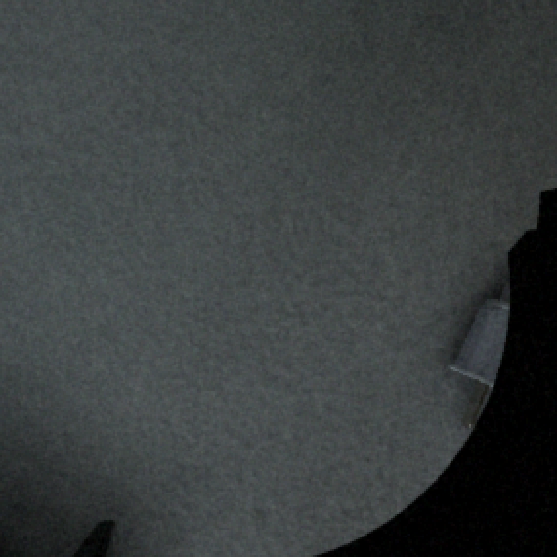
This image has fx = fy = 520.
Checking: how far is the point at (284, 550) from my camera right now?
206 mm

Now find how far the point at (204, 421) is from the point at (214, 458).
14 mm

Tell me the distance from the camera to the point at (141, 393).
195 mm

What's the distance from my viewpoint to the point at (204, 421)?
198 mm

Please verify whether the lens is less than 400 mm from the point at (298, 210).
yes

